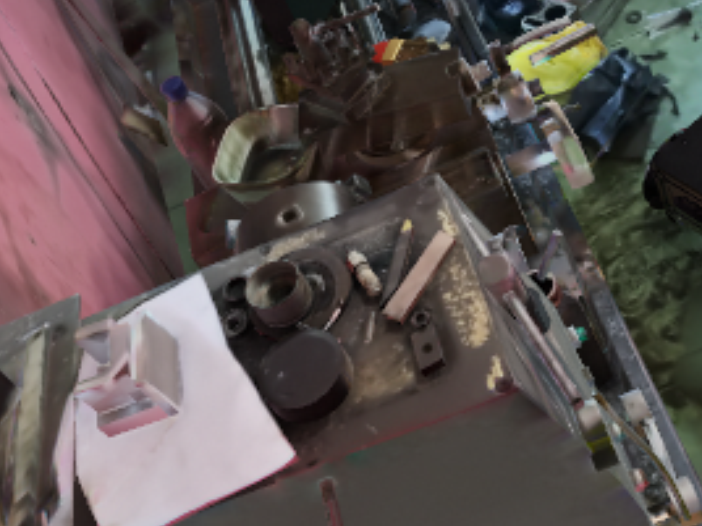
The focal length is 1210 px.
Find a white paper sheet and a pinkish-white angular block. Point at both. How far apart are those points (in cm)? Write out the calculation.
White paper sheet: pixel (158, 467), depth ≈ 83.5 cm
Pinkish-white angular block: pixel (150, 365), depth ≈ 83.5 cm
Offset in the image plane ≈ 7.1 cm
Depth offset = 83.5 - 83.5 = 0.0 cm
Total distance = sqrt(offset in the image plane^2 + depth offset^2) = sqrt(7.1^2 + 0.0^2) = 7.1 cm
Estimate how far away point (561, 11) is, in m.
2.435
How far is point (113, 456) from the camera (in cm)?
85.2
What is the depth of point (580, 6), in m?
2.527
